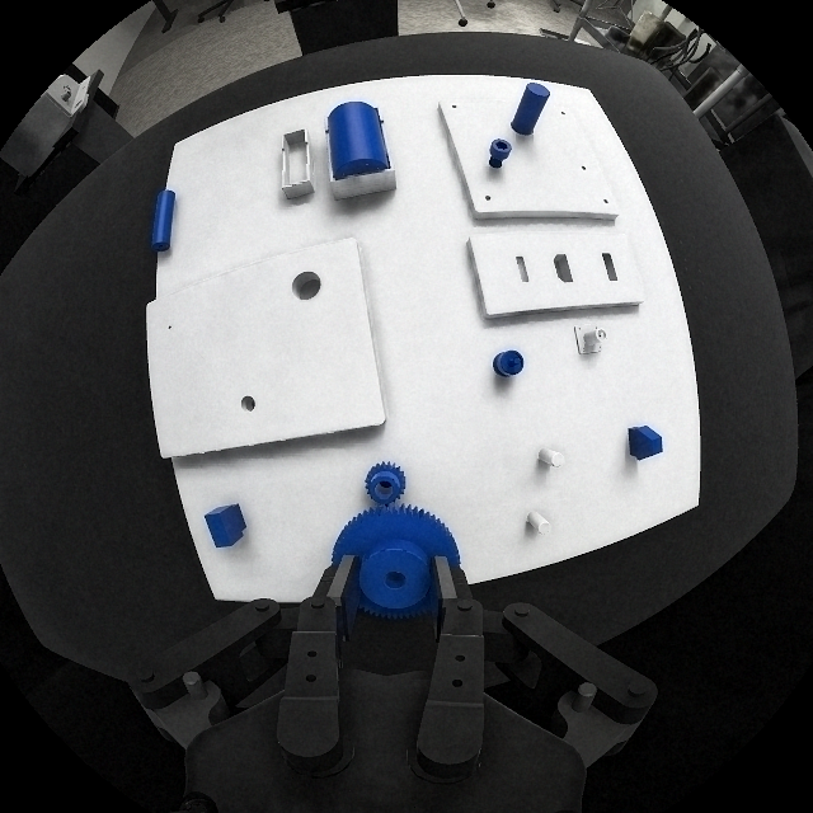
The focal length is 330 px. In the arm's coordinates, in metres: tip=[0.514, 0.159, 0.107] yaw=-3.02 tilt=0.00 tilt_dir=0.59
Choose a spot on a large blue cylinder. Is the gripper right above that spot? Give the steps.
Large blue cylinder: at (355, 155)
Spot straight below the gripper: (397, 534)
Error right in the picture ≈ -0.023 m
Error up in the picture ≈ 0.215 m
Picture right, in the arm's axes = (cos(yaw), sin(yaw)) = (cos(-3.02), sin(-3.02)) = (-0.993, -0.121)
Picture up, in the arm's axes = (-sin(yaw), cos(yaw)) = (0.121, -0.993)
Move = error right × picture right + error up × picture up = -0.023 × (-0.993, -0.121) + 0.215 × (0.121, -0.993) = (0.049, -0.211) m
Goal = tip + move = (0.514, 0.159) + (0.049, -0.211) = (0.563, -0.052) m
Distance to move = √(0.049² + (-0.211)²) = 0.217 m
Lined up (within 0.02 m)? 0.217 ≥ 0.02, so no
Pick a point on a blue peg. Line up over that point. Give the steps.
Blue peg: at (531, 111)
Spot straight below the gripper: (397, 534)
Error right in the picture ≈ 0.087 m
Error up in the picture ≈ 0.268 m
Picture right, in the arm's axes = (cos(yaw), sin(yaw)) = (cos(-3.02), sin(-3.02)) = (-0.993, -0.121)
Picture up, in the arm's axes = (-sin(yaw), cos(yaw)) = (0.121, -0.993)
Move = error right × picture right + error up × picture up = 0.087 × (-0.993, -0.121) + 0.268 × (0.121, -0.993) = (-0.054, -0.277) m
Goal = tip + move = (0.514, 0.159) + (-0.054, -0.277) = (0.460, -0.118) m
Distance to move = √((-0.054)² + (-0.277)²) = 0.282 m
Already lined up (within 0.02 m)? 0.282 ≥ 0.02, so no
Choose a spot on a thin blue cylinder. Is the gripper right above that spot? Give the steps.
Thin blue cylinder: at (160, 226)
Spot straight below the gripper: (397, 534)
Error right in the picture ≈ -0.170 m
Error up in the picture ≈ 0.204 m
Picture right, in the arm's axes = (cos(yaw), sin(yaw)) = (cos(-3.02), sin(-3.02)) = (-0.993, -0.121)
Picture up, in the arm's axes = (-sin(yaw), cos(yaw)) = (0.121, -0.993)
Move = error right × picture right + error up × picture up = -0.170 × (-0.993, -0.121) + 0.204 × (0.121, -0.993) = (0.193, -0.182) m
Goal = tip + move = (0.514, 0.159) + (0.193, -0.182) = (0.707, -0.023) m
Distance to move = √(0.193² + (-0.182)²) = 0.265 m
Lined up (within 0.02 m)? 0.265 ≥ 0.02, so no
